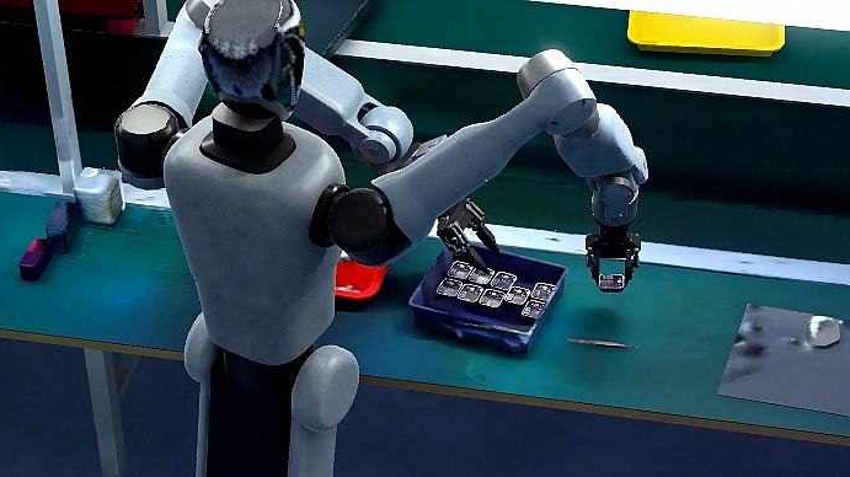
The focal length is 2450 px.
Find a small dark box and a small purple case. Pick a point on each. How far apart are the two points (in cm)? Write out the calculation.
Small dark box: pixel (59, 228), depth: about 441.9 cm
Small purple case: pixel (41, 250), depth: about 440.7 cm
Gap across the image: about 5.1 cm
Depth gap = 441.9 - 440.7 = 1.2 cm
Straight-line distance = sqrt(gap across the image^2 + depth gap^2) = sqrt(5.1^2 + 1.2^2) = 5.2 cm
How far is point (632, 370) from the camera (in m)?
4.158
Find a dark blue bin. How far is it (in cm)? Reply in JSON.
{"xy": [486, 325], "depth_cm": 417.8}
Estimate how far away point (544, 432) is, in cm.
512.0
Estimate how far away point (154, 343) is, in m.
4.254
